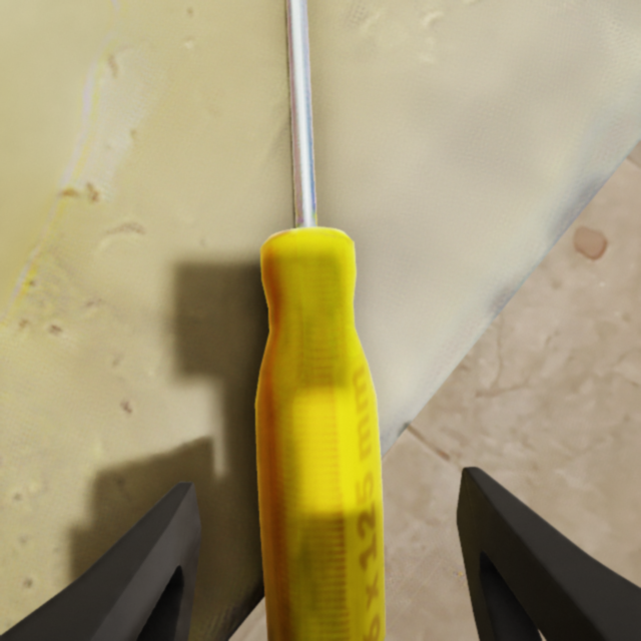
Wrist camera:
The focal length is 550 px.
How far does the yellow handled screwdriver at (x=342, y=580) lie from the point of view of this shot?

4.6 inches

Guess how far point (x=247, y=215) is from the lens.

6.1 inches

How far does the camera sit from point (x=62, y=477)?

5.8 inches

Who is nearer to the camera, point (x=21, y=248) or point (x=310, y=466)?

Point (x=310, y=466)

